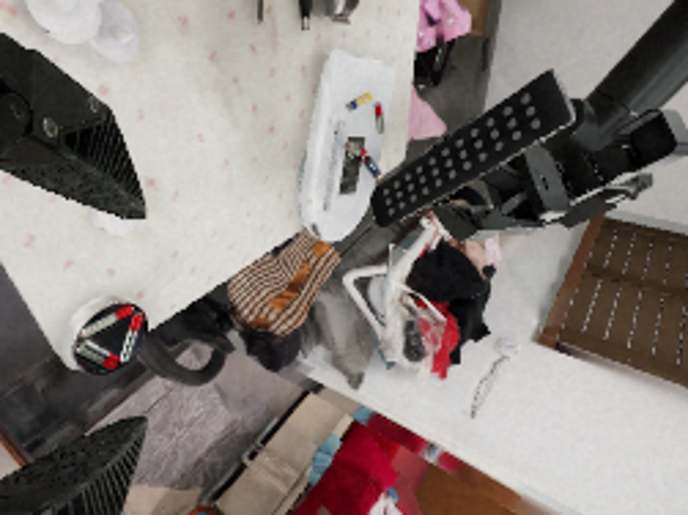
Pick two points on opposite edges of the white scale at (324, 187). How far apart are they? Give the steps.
Real span ≈ 22.3 cm
Opposite edges: (320, 240), (366, 58)
Span in pixels = √((366 − 320)² + (240 − 58)²) = 188 px
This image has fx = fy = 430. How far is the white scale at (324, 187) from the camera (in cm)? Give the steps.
Depth = focal length × real span / span in pixels = 430 × 22.3 / 188 = 51.0 cm
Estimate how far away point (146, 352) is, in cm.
100.1
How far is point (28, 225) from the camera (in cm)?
29.6
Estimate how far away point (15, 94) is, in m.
0.105
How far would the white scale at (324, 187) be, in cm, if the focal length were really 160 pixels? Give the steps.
Depth = focal length × real span / span in pixels = 160 × 22.3 / 188 = 19.0 cm
